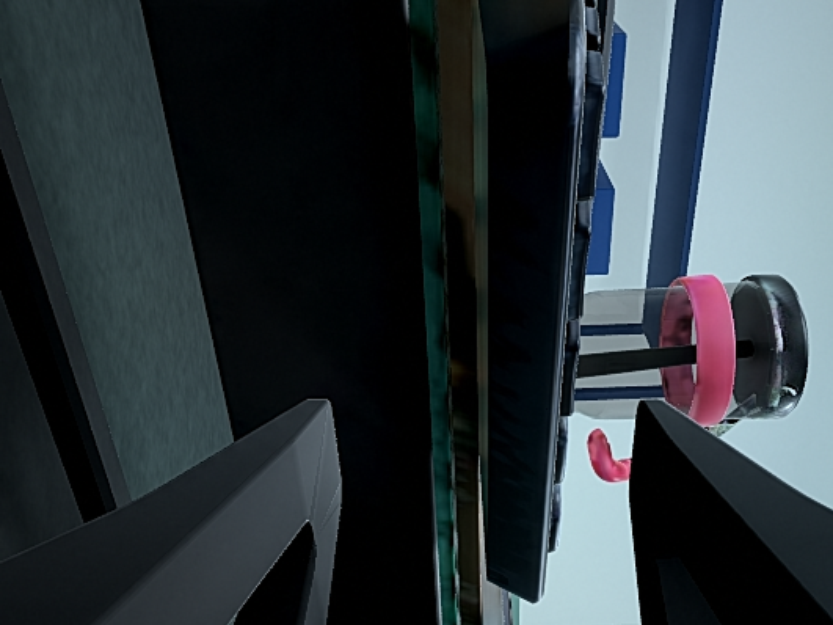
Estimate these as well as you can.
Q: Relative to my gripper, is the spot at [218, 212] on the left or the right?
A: left
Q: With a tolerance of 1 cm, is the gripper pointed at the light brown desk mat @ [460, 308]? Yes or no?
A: no
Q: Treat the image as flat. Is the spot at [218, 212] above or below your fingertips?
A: above
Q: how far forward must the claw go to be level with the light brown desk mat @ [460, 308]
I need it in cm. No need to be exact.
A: 8 cm
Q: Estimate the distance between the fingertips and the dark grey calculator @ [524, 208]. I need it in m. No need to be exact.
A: 0.03 m
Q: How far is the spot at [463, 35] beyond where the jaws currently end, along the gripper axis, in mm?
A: 76 mm
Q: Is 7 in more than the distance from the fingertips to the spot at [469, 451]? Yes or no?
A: yes
